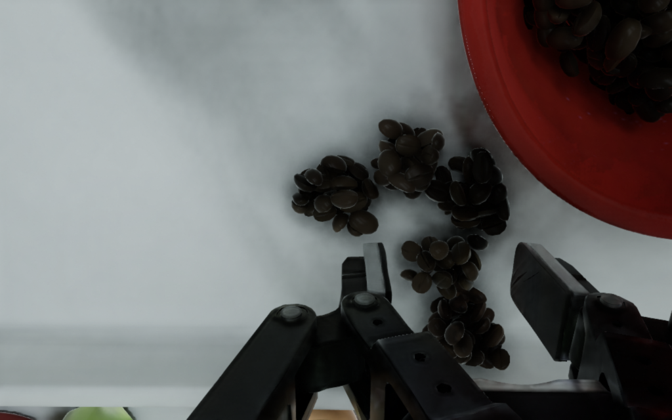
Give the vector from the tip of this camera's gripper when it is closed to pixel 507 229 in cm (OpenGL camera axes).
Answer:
(3.6, 1.1, -3.7)

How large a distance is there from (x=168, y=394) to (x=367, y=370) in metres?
0.13

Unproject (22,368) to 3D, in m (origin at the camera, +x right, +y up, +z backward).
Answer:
(-0.147, -0.074, -0.221)

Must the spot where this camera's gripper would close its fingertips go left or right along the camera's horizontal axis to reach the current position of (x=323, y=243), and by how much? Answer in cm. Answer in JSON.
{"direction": "left", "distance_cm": 4.4}

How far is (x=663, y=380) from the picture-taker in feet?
0.28

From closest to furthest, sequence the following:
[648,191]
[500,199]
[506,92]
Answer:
[506,92] < [648,191] < [500,199]

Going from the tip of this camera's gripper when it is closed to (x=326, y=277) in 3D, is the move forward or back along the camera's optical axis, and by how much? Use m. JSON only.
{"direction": "forward", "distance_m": 0.049}

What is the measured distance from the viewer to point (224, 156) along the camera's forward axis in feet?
0.64

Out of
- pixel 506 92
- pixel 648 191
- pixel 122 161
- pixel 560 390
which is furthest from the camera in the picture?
pixel 122 161

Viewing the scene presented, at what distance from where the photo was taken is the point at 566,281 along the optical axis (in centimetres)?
13.2

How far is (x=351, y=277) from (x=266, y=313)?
95 mm

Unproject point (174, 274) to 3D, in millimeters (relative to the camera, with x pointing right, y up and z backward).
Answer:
(-75, -30, -219)

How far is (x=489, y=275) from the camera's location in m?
0.21

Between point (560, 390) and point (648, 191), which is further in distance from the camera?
point (648, 191)

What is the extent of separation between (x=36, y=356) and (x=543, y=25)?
25.7 centimetres

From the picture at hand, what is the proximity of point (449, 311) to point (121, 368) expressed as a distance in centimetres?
15.3

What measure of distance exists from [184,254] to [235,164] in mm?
50

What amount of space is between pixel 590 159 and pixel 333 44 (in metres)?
0.10

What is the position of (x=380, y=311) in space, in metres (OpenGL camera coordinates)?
(0.011, -0.025, -0.116)

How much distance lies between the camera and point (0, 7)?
0.573ft

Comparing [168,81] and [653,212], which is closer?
[653,212]

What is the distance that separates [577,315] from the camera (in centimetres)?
12.8

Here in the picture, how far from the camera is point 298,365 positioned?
0.10 m

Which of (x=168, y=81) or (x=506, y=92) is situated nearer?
(x=506, y=92)

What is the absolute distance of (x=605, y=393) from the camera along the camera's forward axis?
0.09 metres

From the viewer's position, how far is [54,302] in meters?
0.23

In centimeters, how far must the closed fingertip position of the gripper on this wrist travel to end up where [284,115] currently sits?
8.4
